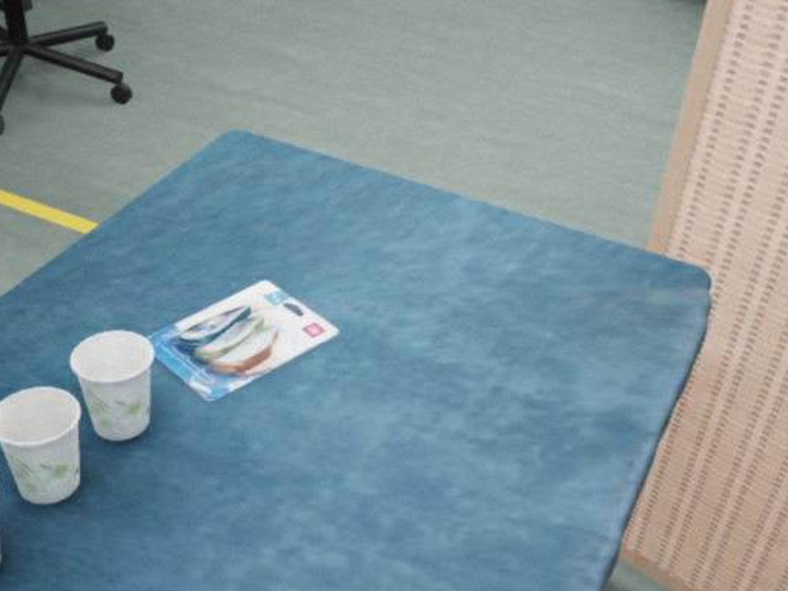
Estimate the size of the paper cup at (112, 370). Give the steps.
Actual size ~ 10.0 cm
Edge pixels: (112, 331), (112, 440)
Size in the image = 440 - 331 = 109 px
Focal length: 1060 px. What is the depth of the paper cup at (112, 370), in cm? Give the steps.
Depth = focal length * actual size / size in the image = 1060 * 10.0 / 109 = 97.2 cm
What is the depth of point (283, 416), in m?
1.02
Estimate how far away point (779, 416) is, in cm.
146.7
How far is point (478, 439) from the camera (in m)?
1.02
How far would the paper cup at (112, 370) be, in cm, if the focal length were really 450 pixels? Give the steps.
Depth = focal length * actual size / size in the image = 450 * 10.0 / 109 = 41.3 cm
